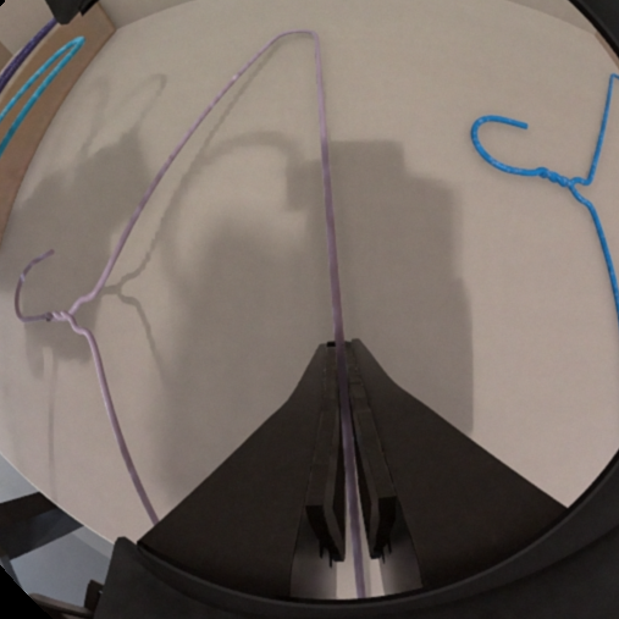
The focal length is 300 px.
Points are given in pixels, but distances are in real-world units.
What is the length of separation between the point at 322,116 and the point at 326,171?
39 millimetres

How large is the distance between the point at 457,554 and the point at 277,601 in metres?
0.025

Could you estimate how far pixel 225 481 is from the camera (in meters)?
0.039

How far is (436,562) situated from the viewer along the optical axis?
23 millimetres

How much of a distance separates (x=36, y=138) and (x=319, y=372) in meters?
0.403

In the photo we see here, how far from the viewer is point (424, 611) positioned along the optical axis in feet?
0.032

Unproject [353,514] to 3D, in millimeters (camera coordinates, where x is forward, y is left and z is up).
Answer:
(87, -13, -71)

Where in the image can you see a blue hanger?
(496,164)

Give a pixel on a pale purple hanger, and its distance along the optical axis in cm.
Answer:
(335, 292), 10.7 cm

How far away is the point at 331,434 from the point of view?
49 millimetres

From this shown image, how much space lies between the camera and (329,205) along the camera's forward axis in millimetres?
116

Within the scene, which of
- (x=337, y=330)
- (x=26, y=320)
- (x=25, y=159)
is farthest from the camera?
(x=25, y=159)

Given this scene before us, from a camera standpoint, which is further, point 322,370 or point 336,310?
point 336,310

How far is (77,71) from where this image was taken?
22.0 centimetres

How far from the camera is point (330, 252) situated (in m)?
0.111

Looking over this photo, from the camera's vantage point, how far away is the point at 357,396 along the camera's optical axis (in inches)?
2.31

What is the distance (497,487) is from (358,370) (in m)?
0.045

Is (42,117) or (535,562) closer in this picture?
(535,562)

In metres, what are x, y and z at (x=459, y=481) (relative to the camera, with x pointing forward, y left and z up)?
(0.033, -0.019, -0.024)
